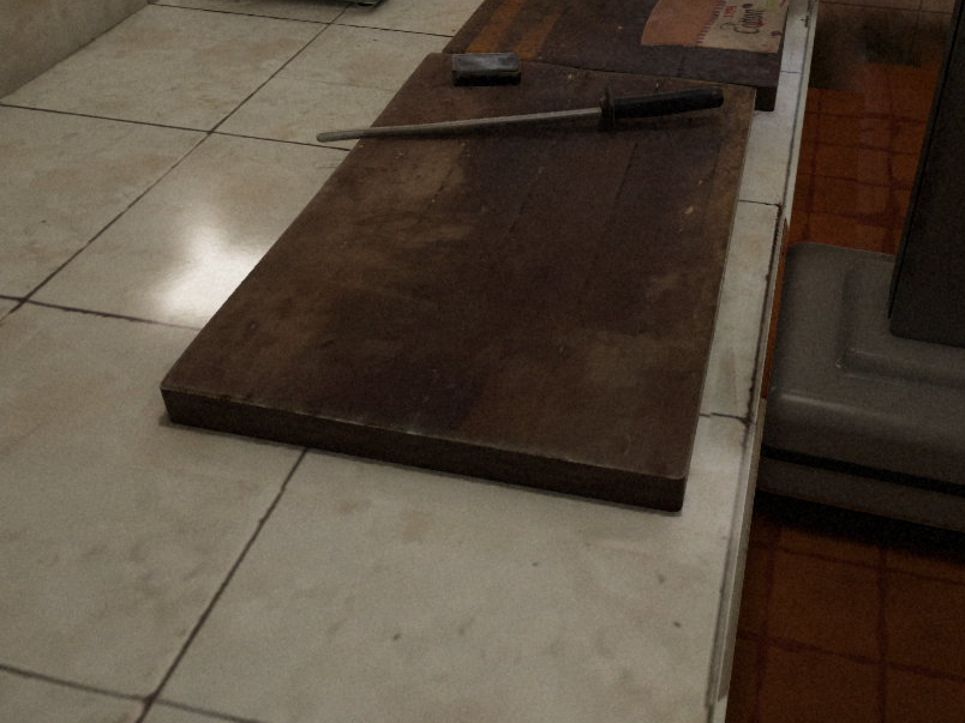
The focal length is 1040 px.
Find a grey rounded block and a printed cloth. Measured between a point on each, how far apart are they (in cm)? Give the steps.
Grey rounded block: pixel (468, 67), depth: about 118.5 cm
Printed cloth: pixel (702, 12), depth: about 136.4 cm
Gap across the image: about 30.6 cm
Depth gap = 136.4 - 118.5 = 17.9 cm
Straight-line distance = sqrt(gap across the image^2 + depth gap^2) = sqrt(30.6^2 + 17.9^2) = 35.5 cm
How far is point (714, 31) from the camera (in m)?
1.314
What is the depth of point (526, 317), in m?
0.850
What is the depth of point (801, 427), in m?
1.682
